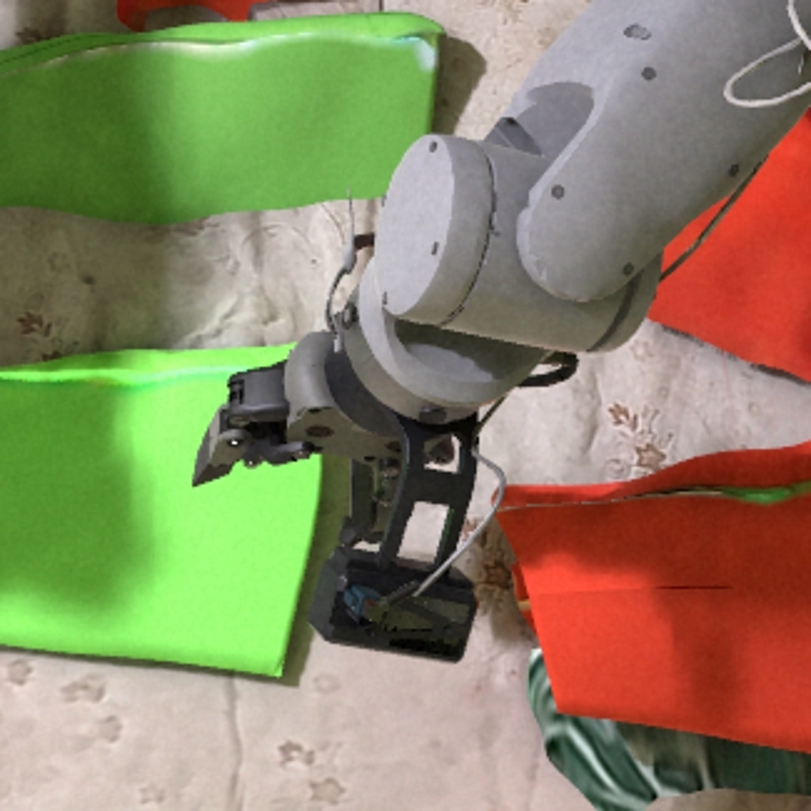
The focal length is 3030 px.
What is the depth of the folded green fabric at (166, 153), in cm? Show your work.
True size ≈ 10.0 cm
Opposite edges: (156, 30), (172, 224)
Size in the image = √((172 - 156)² + (224 - 30)²) = 195 px
Distance from the camera = focal length × true size / size in the image = 3030 × 10.0 / 195 = 155.4 cm
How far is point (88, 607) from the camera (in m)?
1.504
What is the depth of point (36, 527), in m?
1.513
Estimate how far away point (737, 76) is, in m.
1.181
